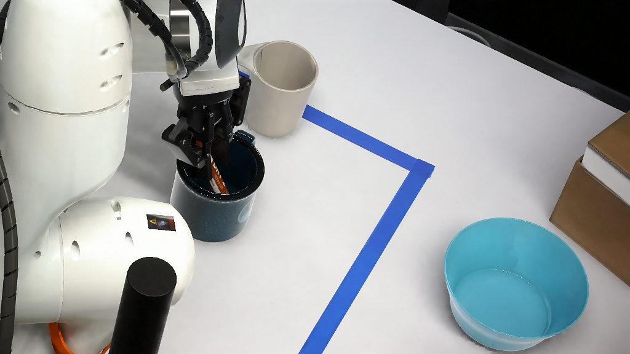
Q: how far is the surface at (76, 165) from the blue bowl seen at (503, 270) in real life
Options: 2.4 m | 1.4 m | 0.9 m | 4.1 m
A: 0.9 m
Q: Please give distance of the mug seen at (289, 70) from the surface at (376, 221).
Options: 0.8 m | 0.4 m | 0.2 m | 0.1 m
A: 0.2 m
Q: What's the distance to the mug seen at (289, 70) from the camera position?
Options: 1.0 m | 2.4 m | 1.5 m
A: 2.4 m
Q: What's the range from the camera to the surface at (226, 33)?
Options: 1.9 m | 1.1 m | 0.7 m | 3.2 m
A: 1.9 m
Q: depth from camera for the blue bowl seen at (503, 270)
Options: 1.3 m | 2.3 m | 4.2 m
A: 2.3 m
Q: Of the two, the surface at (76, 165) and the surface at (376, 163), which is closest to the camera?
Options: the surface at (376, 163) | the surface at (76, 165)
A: the surface at (76, 165)
